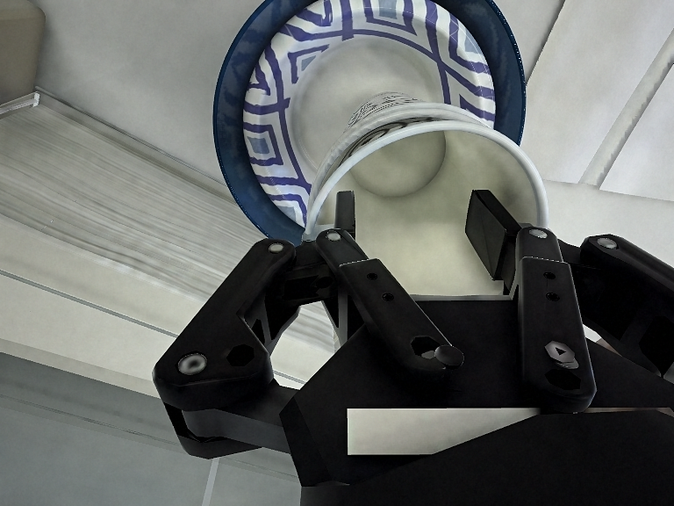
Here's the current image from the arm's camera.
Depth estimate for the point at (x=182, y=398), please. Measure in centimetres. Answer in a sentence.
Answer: From the look of it, the point at (x=182, y=398) is 7.5 centimetres from the camera.
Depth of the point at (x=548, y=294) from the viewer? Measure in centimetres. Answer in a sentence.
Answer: The point at (x=548, y=294) sits 8.8 centimetres from the camera.
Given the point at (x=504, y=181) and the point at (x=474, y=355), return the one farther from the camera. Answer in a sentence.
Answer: Ranking the point at (x=504, y=181) and the point at (x=474, y=355) by depth, the farther comes out as the point at (x=504, y=181).
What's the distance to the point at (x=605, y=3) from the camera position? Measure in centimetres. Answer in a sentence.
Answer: From where the picture was taken, the point at (x=605, y=3) is about 23.5 centimetres away.
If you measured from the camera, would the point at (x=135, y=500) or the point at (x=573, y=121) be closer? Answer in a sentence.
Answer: The point at (x=135, y=500) and the point at (x=573, y=121) differ in depth, and the closer of them is the point at (x=135, y=500).
